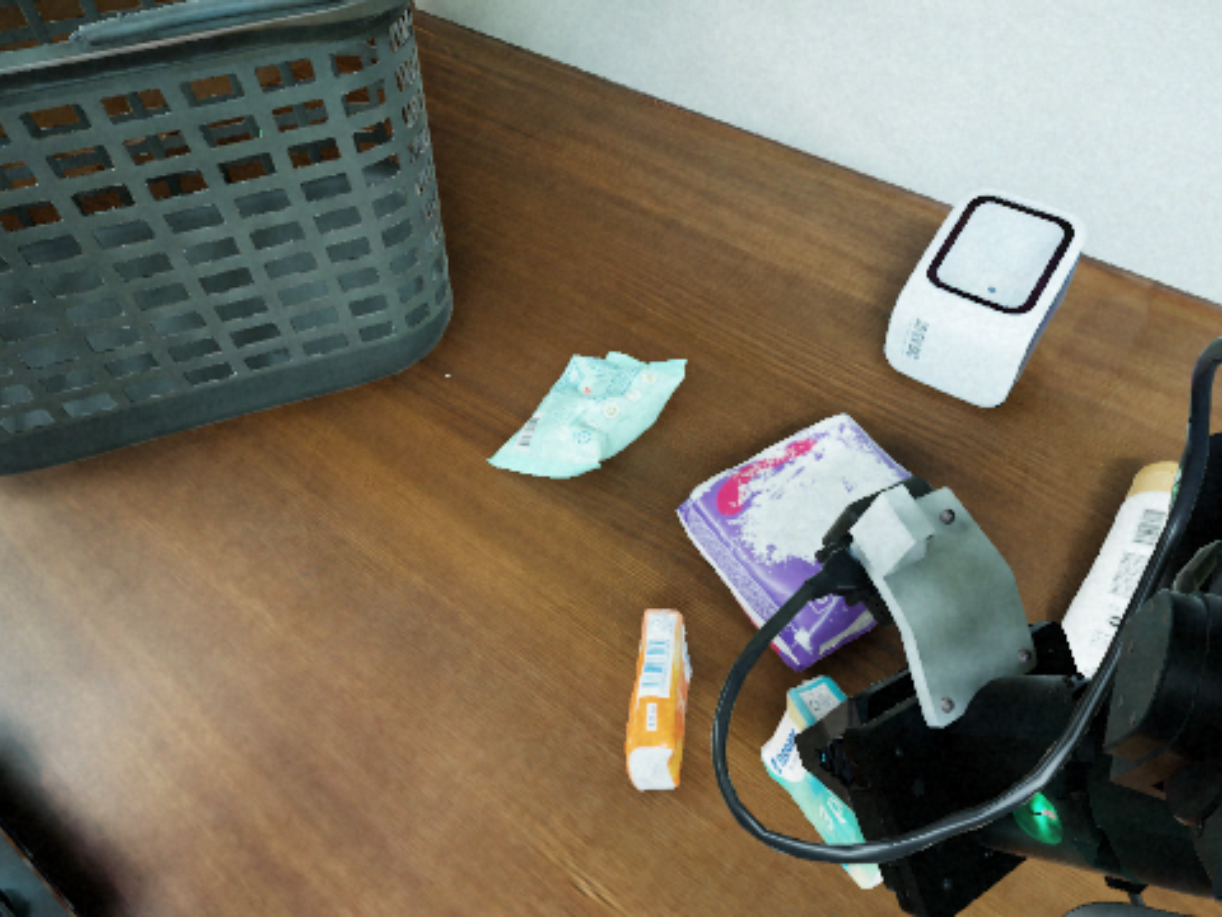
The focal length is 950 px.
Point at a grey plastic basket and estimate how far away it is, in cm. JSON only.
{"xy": [95, 362], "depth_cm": 56.2}
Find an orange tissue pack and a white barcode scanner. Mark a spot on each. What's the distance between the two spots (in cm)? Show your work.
Orange tissue pack: pixel (658, 701), depth ≈ 44.3 cm
White barcode scanner: pixel (978, 309), depth ≈ 60.7 cm
Difference across the image ≈ 29.0 cm
Depth difference = 60.7 − 44.3 = 16.4 cm
Total distance = √(difference across the image² + depth difference²) = √(29.0² + 16.4²) = 33.3 cm
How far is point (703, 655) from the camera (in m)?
0.519
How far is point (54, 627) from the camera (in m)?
0.544
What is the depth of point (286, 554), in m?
0.573
